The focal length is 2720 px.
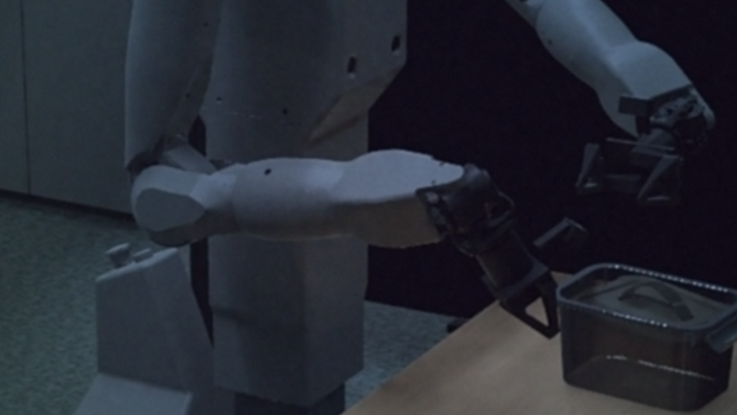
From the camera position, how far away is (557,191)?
16.053ft

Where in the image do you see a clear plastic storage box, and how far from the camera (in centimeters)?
(669, 353), 350.4 centimeters

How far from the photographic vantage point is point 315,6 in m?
3.558

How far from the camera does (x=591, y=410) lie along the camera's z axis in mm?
3551

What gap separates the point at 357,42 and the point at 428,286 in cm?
150.4

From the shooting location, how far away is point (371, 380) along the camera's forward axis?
517.0cm

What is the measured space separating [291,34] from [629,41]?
0.559 metres

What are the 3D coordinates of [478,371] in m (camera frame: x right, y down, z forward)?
(0.149, 0.221, 3.674)

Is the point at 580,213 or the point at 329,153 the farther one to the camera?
the point at 580,213

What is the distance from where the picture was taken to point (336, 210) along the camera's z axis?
11.135 feet

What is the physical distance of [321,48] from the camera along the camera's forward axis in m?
3.572

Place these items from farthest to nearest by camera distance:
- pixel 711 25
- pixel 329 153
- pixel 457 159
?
pixel 457 159
pixel 711 25
pixel 329 153

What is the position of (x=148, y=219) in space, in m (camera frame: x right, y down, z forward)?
(-0.286, 0.015, 3.530)

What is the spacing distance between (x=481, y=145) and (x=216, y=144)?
128.5cm

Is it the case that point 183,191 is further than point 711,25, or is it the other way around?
point 711,25

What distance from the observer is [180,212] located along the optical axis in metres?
3.501

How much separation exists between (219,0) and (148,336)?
2.122 feet

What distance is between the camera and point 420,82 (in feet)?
16.164
